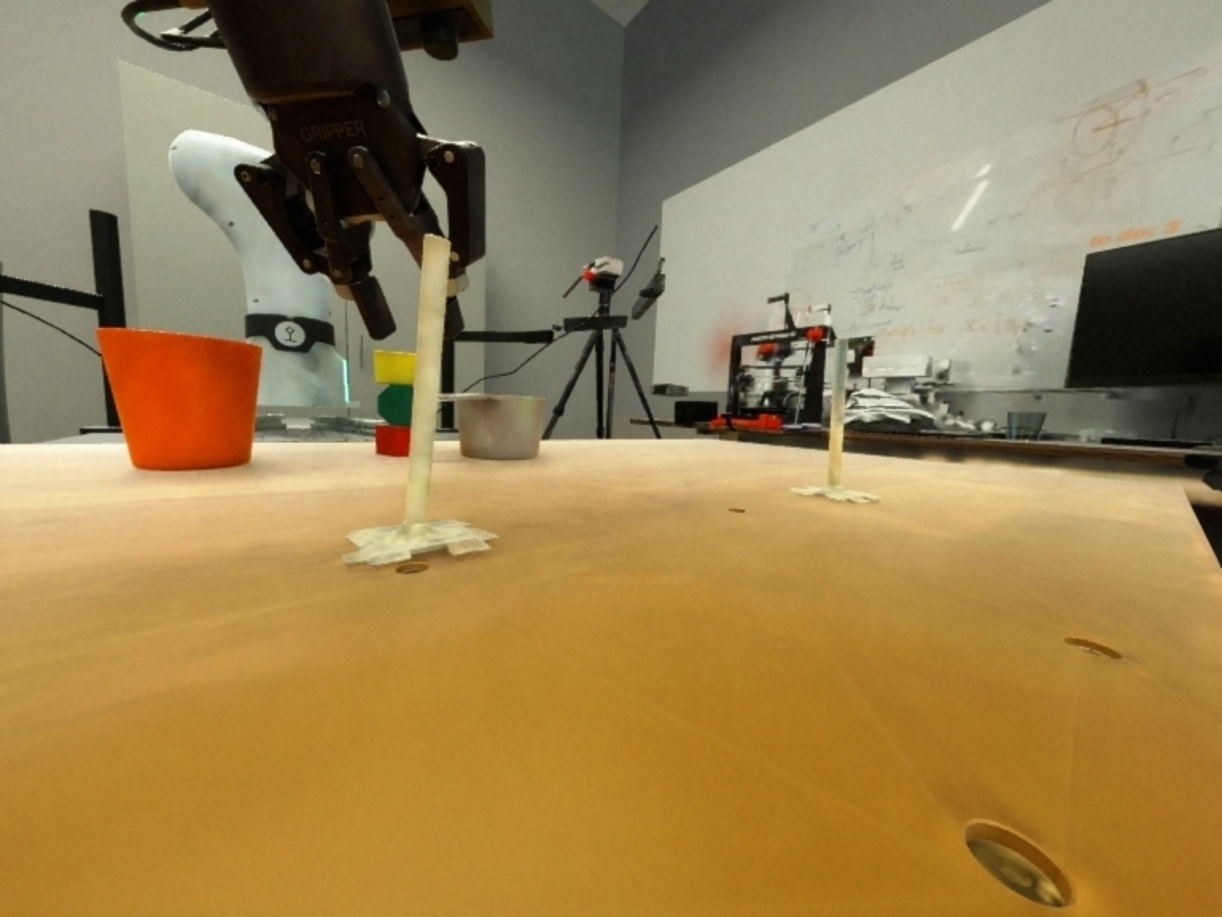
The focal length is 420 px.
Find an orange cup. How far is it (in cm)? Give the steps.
Location: (217, 379)
Edge pixels: (167, 470), (179, 334)
Size in pixels = √((179 - 167)² + (470 - 334)²) = 137 px
Actual size ≈ 8.4 cm
Depth = focal length · actual size / size in pixels = 420 · 8.4 / 137 = 25.8 cm
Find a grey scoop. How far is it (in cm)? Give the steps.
Location: (521, 425)
Edge pixels: (488, 459), (491, 395)
Size in pixels = √((491 - 488)² + (459 - 395)²) = 64 px
Actual size ≈ 5.9 cm
Depth = focal length · actual size / size in pixels = 420 · 5.9 / 64 = 38.7 cm
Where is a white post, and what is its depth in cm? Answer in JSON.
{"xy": [430, 535], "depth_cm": 14.5}
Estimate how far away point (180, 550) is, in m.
0.132
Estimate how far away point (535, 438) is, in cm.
39.9
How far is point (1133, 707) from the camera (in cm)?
7.6
